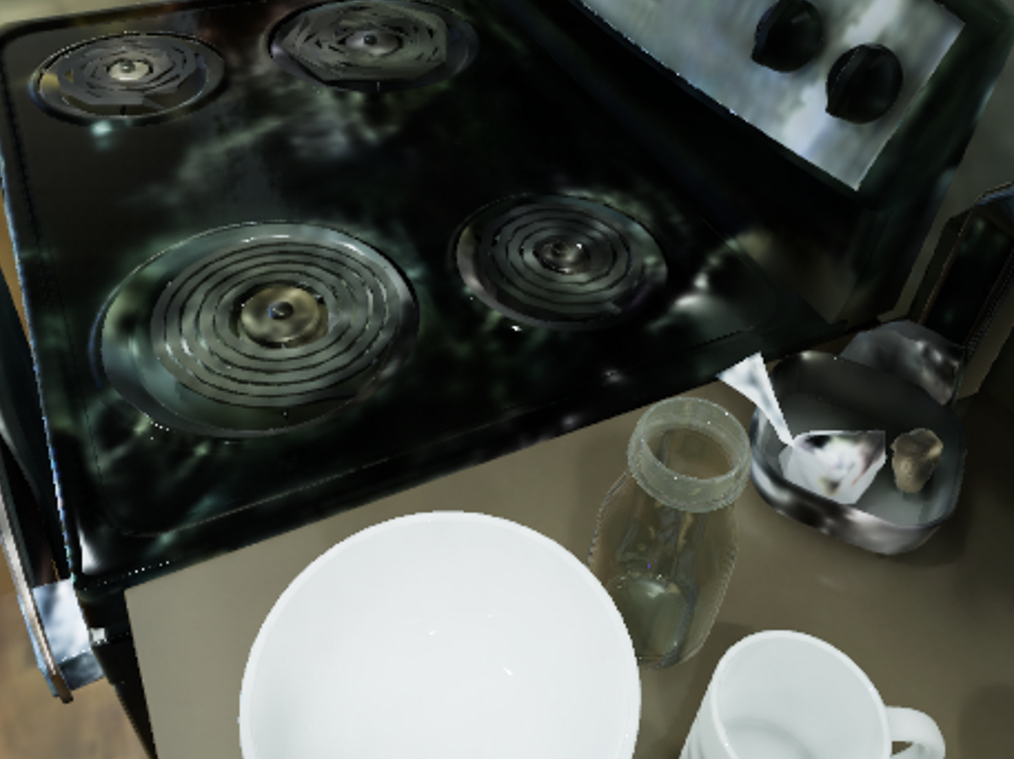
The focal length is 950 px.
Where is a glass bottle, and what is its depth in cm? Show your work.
Position in the image: (640, 538)
Endpoints: (597, 514), (738, 550)
Span in pixels = √((738 − 597)² + (550 − 514)²) = 146 px
True span ≈ 7.4 cm
Distance = focal length × true span / span in pixels = 950 × 7.4 / 146 = 48.2 cm
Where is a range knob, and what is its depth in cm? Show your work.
Position in the image: (791, 21)
Endpoints: (759, 23), (818, 46)
Span in pixels = √((818 − 759)² + (46 − 23)²) = 63 px
True span ≈ 4.7 cm
Distance = focal length × true span / span in pixels = 950 × 4.7 / 63 = 70.9 cm
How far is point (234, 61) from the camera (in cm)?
102.7
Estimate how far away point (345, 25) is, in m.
1.101
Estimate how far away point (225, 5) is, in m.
1.123
